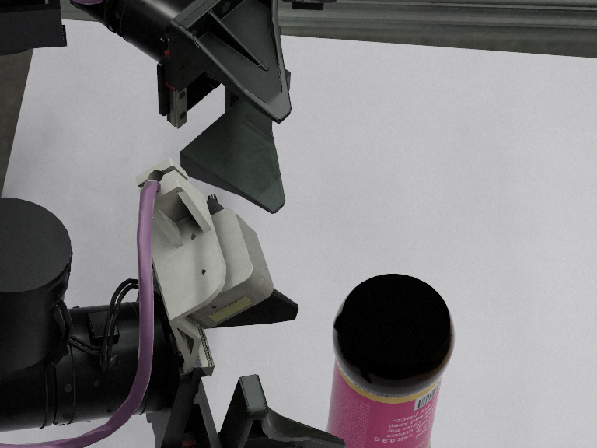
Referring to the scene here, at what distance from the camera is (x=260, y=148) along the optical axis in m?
1.022

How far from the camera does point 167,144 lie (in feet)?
3.935

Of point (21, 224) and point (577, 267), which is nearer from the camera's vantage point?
point (21, 224)

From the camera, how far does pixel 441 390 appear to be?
1083 mm

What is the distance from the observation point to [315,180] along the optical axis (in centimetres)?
118.4

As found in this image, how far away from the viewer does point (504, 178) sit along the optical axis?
1.191 m

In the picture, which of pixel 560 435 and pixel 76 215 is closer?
pixel 560 435

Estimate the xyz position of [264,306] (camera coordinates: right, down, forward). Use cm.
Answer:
(-1.9, 4.6, 88.2)

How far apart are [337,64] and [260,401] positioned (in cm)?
55.1

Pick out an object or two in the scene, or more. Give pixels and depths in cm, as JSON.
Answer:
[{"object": "soy sauce bottle", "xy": [416, 341], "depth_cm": 82.8}]

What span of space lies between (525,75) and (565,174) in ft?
0.332

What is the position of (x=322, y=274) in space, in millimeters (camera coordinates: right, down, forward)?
(18, 37, 1135)

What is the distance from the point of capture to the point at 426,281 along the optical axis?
113.5 centimetres

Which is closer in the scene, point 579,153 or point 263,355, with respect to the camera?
point 263,355

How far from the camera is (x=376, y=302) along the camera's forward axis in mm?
842

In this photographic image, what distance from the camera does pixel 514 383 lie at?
1.088 m

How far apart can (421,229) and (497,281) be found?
0.227 ft

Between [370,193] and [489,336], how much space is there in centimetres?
14.7
